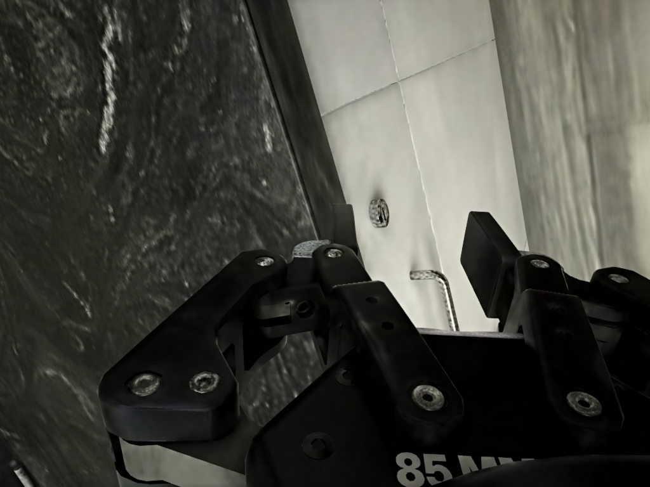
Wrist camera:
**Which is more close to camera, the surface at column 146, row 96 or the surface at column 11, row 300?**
The surface at column 146, row 96, by the look of it.

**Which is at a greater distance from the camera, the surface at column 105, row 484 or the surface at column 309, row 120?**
The surface at column 105, row 484 sits farther back.

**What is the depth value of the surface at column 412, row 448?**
It's about 73 mm away.

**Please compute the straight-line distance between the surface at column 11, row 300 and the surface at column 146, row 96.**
I'd say 302 mm.

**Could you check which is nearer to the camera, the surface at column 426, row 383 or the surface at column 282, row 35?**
The surface at column 426, row 383 is nearer.

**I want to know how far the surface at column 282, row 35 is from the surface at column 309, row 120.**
Estimated: 44 mm.

